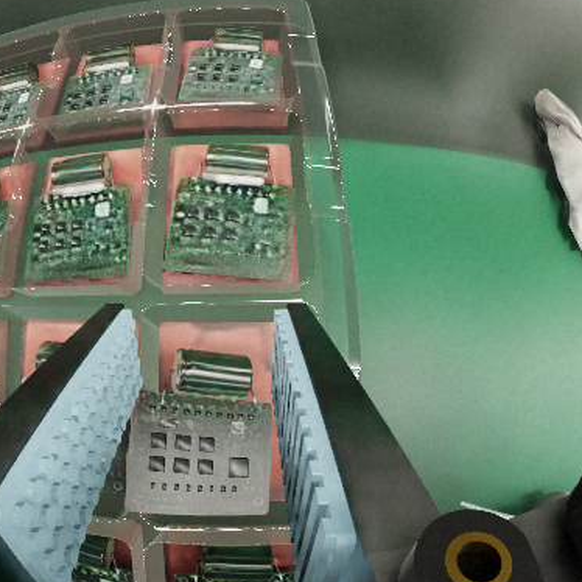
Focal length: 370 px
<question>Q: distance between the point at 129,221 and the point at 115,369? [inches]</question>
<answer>3.8 inches</answer>
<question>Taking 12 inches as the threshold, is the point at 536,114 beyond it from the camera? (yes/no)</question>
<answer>No</answer>
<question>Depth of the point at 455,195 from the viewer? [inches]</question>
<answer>7.2 inches</answer>
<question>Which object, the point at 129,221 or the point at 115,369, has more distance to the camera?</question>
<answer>The point at 129,221</answer>
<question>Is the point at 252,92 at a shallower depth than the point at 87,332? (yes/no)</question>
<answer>No</answer>
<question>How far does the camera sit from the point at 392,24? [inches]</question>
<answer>8.6 inches</answer>
